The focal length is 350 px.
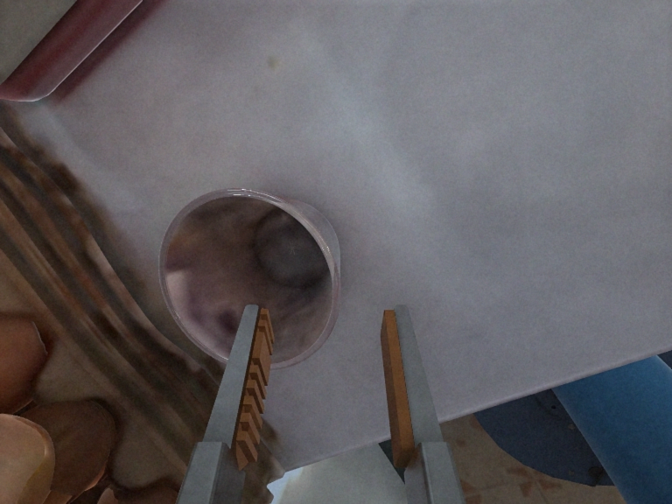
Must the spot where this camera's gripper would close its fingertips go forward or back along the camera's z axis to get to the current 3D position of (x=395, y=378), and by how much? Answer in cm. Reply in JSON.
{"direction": "back", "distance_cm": 2.1}

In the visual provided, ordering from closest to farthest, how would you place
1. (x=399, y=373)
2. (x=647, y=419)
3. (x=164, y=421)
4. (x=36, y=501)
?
(x=399, y=373) < (x=36, y=501) < (x=164, y=421) < (x=647, y=419)

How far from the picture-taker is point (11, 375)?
13.7cm

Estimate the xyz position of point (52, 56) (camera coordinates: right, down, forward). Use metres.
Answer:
(-0.129, -0.089, 0.159)

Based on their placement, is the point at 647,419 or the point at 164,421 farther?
the point at 647,419

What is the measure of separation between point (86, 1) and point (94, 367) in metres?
0.159

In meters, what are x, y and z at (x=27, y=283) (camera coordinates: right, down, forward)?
(-0.137, 0.014, 0.155)

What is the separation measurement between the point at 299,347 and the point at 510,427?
2.642 ft

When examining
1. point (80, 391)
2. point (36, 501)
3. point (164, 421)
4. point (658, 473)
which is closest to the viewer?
point (36, 501)

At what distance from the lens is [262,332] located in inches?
3.83

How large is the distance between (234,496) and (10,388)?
0.120 metres

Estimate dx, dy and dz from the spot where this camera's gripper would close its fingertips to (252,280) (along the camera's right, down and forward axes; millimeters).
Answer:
(-40, -7, 68)

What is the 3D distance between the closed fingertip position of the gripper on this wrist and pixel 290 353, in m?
0.036

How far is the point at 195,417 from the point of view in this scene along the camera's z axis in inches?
7.50

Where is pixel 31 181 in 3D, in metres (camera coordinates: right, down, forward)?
(-0.165, -0.038, 0.189)

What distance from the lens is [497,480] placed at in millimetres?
1098

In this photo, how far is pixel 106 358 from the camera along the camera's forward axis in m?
0.170

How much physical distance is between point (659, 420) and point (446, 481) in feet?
1.908

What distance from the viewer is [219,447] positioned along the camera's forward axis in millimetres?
72

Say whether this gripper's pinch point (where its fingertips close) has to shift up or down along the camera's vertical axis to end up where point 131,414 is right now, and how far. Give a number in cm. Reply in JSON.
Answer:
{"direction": "down", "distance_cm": 5.3}

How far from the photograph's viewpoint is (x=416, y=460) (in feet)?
0.248

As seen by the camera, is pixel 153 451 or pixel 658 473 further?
pixel 658 473

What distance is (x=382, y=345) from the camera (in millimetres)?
107

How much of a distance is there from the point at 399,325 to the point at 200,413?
5.77 inches

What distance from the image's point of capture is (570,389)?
0.599 metres

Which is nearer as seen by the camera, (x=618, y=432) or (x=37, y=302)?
(x=37, y=302)

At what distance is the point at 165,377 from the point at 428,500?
0.538 feet
